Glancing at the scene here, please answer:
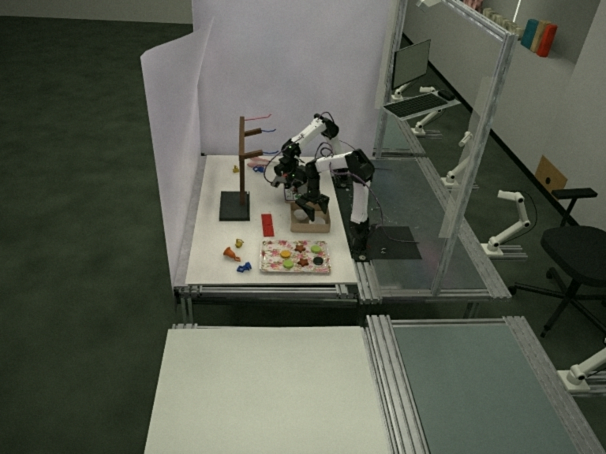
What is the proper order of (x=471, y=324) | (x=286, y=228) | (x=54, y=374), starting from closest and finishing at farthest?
(x=471, y=324)
(x=286, y=228)
(x=54, y=374)

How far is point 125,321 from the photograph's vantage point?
276.7cm

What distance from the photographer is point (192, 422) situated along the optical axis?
4.808ft

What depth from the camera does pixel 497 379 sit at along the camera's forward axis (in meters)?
1.662

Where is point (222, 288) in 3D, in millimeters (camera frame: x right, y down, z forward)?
(-322, 246, 1963)

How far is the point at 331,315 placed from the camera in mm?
2904

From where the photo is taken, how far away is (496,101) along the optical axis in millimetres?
1505

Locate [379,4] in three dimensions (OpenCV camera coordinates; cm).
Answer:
(39.2, -113.5, 248.4)

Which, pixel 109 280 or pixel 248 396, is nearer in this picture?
pixel 248 396

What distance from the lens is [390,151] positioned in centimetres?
302.7

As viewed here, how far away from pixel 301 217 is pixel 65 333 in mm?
1467

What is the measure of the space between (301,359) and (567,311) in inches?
85.02

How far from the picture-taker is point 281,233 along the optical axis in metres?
2.264

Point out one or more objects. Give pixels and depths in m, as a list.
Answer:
- computer keyboard [405,108]: 2.575 m
- stand [240,206]: 2.387 m
- floral tray [274,262]: 2.089 m

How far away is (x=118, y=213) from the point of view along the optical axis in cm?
361.3

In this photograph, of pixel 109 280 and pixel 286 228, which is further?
pixel 109 280

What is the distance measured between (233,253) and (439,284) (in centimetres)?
86.2

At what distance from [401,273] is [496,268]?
5.176 ft
